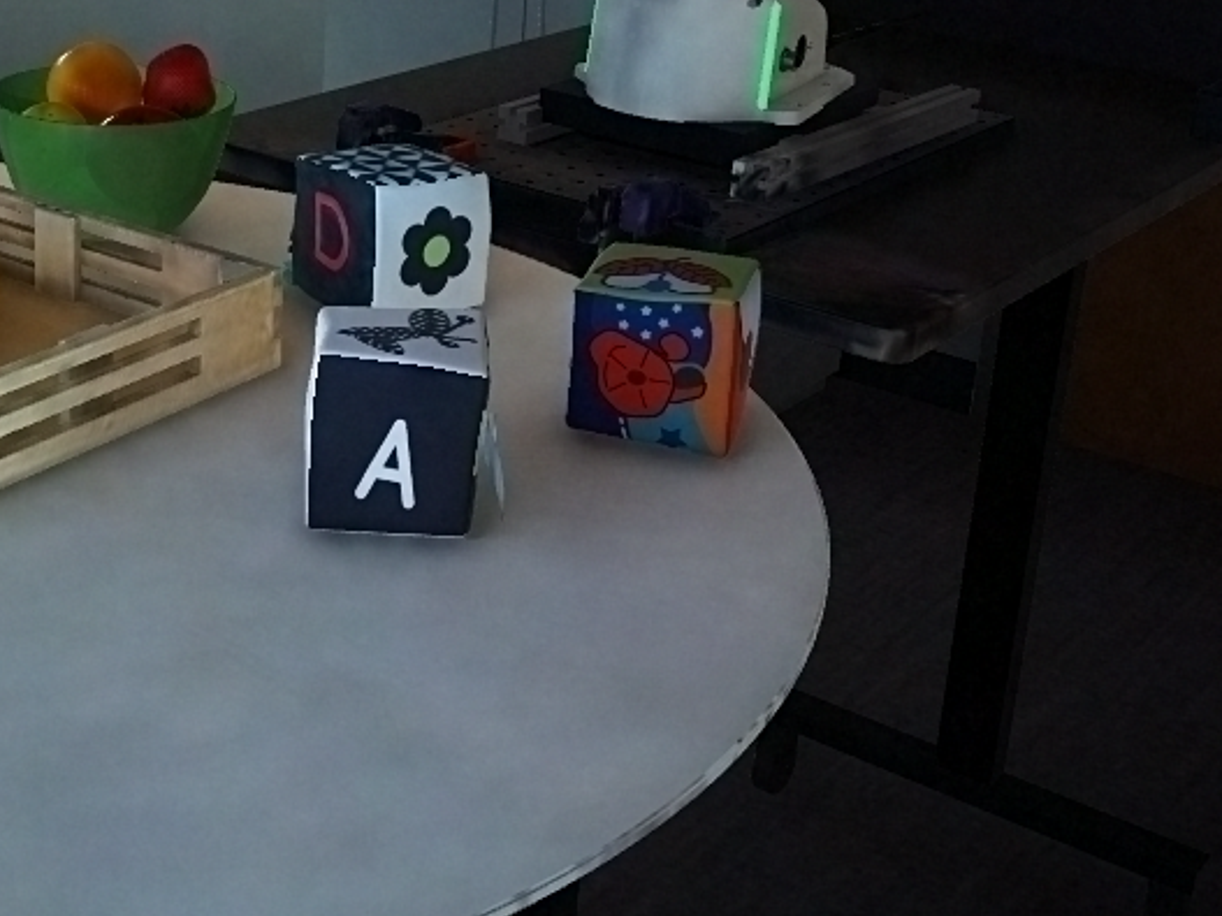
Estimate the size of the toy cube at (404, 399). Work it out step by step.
Real size ≈ 10.7 cm
Opposite edges: (404, 308), (404, 535)
Apparent size = 535 − 308 = 227 px
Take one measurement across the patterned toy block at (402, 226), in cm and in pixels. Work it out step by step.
Real size ≈ 11.3 cm
Opposite edges: (292, 226), (491, 226)
Apparent size = 491 − 292 = 199 px
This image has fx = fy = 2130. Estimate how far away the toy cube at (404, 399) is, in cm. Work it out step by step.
Depth = focal length × real size ÷ apparent size = 2130 × 10.7 ÷ 227 = 100.4 cm
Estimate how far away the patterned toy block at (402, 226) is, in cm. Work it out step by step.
Depth = focal length × real size ÷ apparent size = 2130 × 11.3 ÷ 199 = 120.9 cm
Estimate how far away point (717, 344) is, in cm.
101.6
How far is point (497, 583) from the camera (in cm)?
90.6
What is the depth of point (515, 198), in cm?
148.2
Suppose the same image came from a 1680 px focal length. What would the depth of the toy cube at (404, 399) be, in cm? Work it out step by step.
Depth = focal length × real size ÷ apparent size = 1680 × 10.7 ÷ 227 = 79.2 cm
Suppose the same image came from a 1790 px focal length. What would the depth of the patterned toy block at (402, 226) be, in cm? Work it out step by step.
Depth = focal length × real size ÷ apparent size = 1790 × 11.3 ÷ 199 = 101.6 cm
